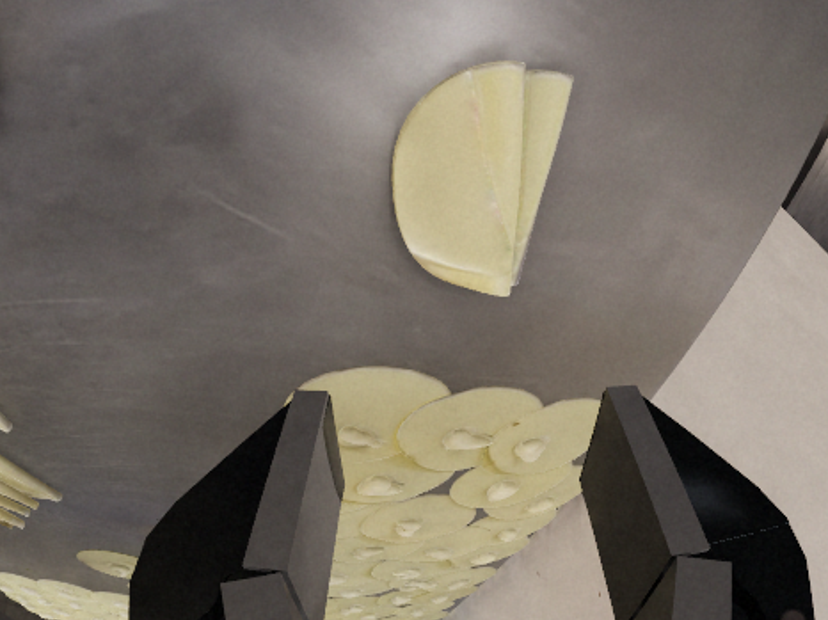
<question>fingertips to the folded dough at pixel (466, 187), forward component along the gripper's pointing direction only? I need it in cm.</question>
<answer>8.0</answer>
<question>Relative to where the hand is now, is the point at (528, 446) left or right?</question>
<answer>right</answer>
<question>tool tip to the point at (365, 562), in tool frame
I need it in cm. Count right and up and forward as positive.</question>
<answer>[-6.5, -35.1, +17.3]</answer>
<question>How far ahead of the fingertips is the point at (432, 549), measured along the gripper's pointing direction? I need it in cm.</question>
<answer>17.9</answer>
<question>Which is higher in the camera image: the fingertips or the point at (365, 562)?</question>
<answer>the fingertips</answer>
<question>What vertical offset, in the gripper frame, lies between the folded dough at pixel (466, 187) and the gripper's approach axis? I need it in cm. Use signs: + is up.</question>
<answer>+2.3</answer>
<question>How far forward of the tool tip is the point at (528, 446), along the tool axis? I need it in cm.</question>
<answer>14.2</answer>
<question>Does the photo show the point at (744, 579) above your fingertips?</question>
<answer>no</answer>
